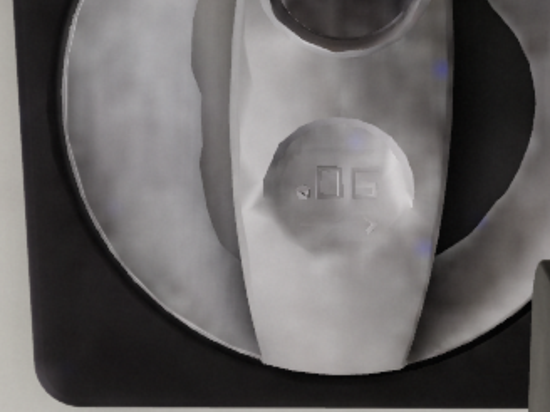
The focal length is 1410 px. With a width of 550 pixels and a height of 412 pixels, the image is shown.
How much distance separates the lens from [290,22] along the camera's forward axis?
17.5 cm

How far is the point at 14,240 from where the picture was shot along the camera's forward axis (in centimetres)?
20.0

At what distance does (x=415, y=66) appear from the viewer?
6.89 inches

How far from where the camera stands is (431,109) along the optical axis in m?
0.18

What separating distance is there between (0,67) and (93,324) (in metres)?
0.04

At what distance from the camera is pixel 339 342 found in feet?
0.63

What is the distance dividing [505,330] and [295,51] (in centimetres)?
5.1

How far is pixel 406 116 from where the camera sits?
0.578 feet

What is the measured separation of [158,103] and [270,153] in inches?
0.88

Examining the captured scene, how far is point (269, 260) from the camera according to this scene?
0.18m

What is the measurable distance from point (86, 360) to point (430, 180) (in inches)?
2.21

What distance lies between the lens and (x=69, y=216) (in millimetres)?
194

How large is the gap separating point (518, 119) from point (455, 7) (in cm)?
1.7

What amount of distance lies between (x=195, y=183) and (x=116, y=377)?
1.17 inches

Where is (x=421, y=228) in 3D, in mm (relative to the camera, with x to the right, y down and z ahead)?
(19, 3, 181)

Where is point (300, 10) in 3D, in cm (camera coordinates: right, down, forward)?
(0.3, -2.4, 17.4)

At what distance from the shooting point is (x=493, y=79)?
0.19 meters

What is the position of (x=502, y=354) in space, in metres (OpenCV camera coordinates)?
(0.032, 0.021, 0.196)
